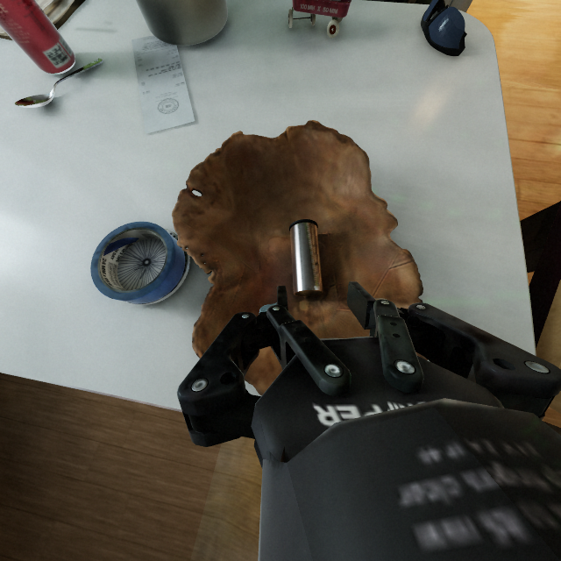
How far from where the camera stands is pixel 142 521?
2.528 feet

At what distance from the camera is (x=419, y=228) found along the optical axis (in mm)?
263

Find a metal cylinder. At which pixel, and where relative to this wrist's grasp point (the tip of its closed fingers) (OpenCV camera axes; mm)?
[309,285], offset (-1, -6, 31)

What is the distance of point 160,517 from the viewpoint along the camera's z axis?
0.773 m

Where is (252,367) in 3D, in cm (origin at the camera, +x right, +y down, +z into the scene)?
(-2.6, 7.9, 18.1)

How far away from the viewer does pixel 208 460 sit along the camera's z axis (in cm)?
81.8

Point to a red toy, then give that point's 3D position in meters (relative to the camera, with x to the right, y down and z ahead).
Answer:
(301, 6), at (0.035, -0.467, 0.342)

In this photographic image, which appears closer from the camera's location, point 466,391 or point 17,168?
point 466,391

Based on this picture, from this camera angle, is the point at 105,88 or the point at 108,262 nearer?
the point at 108,262

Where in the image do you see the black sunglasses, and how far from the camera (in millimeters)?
(441, 39), 340 millimeters

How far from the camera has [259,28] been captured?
38.0 cm

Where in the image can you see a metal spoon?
(44, 99)

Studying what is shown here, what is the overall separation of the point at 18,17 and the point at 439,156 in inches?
25.54

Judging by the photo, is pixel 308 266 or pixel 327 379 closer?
pixel 327 379

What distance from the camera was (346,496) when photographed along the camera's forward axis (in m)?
0.031

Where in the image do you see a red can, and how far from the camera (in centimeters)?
(17, 26), 29.9 centimeters

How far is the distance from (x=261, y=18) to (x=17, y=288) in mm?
611

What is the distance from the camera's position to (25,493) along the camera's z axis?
2.633 feet

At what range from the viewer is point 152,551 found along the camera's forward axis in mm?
747

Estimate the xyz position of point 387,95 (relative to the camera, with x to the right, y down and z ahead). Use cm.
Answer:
(17.4, -30.1, 32.7)

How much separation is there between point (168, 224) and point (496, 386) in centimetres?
32.7

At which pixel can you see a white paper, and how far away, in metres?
(168,110), 0.327 metres

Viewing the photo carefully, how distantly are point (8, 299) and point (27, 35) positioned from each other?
0.408m
